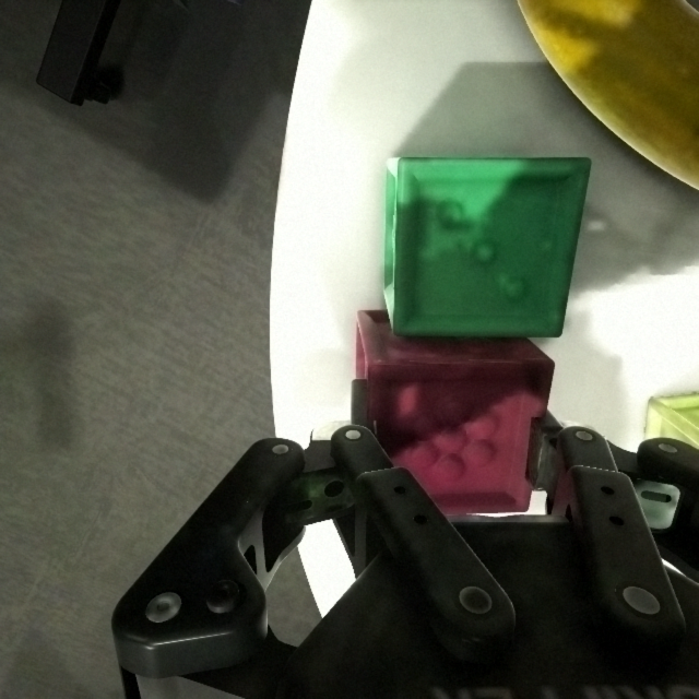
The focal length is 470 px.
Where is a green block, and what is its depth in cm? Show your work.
Pixel: (499, 216)
Edges: (487, 157), (487, 337)
Apparent size = 337 - 157 = 180 px
True size: about 5.3 cm
Depth = focal length * true size / apparent size = 470 * 5.3 / 180 = 13.8 cm
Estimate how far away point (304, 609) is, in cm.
125.2
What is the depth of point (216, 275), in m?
0.950
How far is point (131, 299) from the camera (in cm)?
97.0
